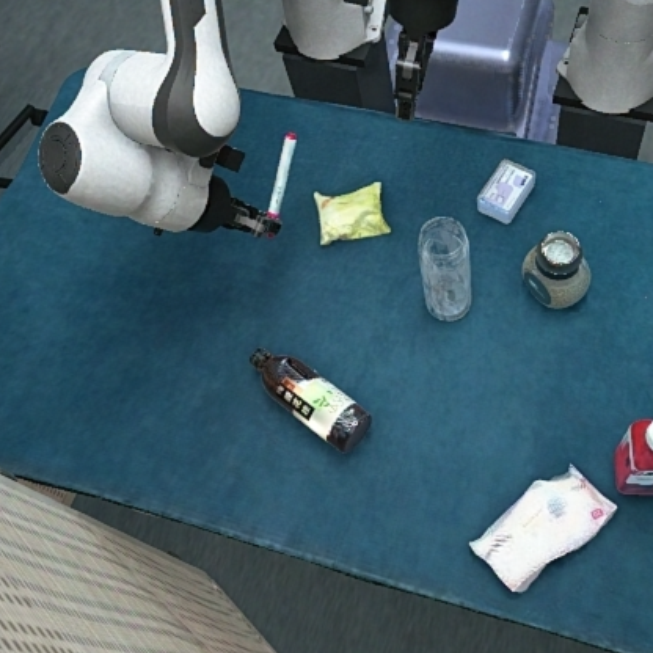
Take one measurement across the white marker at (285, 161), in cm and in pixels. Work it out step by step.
Actual size ≈ 11.1 cm
Edges: (273, 213), (292, 133)
Size in pixels = √((292 - 273)² + (213 - 133)²) = 82 px
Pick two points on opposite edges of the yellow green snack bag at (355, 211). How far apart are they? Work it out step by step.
Actual size ≈ 9.2 cm
Edges: (320, 218), (379, 208)
Size in pixels = √((379 - 320)² + (218 - 208)²) = 60 px
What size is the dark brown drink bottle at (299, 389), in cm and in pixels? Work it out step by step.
Actual size ≈ 18.4 cm
Edges: (260, 358), (362, 438)
Size in pixels = √((362 - 260)² + (438 - 358)²) = 130 px
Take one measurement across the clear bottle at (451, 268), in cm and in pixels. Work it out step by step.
Actual size ≈ 6.6 cm
Edges: (421, 270), (470, 267)
Size in pixels = √((470 - 421)² + (270 - 267)²) = 49 px
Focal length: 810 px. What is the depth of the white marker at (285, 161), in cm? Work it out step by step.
Depth = focal length × actual size / size in pixels = 810 × 11.1 / 82 = 109.6 cm
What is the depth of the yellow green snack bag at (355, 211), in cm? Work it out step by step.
Depth = focal length × actual size / size in pixels = 810 × 9.2 / 60 = 124.2 cm
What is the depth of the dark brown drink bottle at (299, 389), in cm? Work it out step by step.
Depth = focal length × actual size / size in pixels = 810 × 18.4 / 130 = 114.6 cm
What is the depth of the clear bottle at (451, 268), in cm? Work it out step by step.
Depth = focal length × actual size / size in pixels = 810 × 6.6 / 49 = 109.1 cm
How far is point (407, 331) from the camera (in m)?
1.178
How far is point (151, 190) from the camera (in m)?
0.877
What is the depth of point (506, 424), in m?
1.104
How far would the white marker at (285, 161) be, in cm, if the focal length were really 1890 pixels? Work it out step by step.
Depth = focal length × actual size / size in pixels = 1890 × 11.1 / 82 = 255.8 cm
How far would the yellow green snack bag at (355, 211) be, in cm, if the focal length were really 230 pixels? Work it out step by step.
Depth = focal length × actual size / size in pixels = 230 × 9.2 / 60 = 35.3 cm
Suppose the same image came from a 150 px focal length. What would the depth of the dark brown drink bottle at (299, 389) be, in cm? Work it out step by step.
Depth = focal length × actual size / size in pixels = 150 × 18.4 / 130 = 21.2 cm
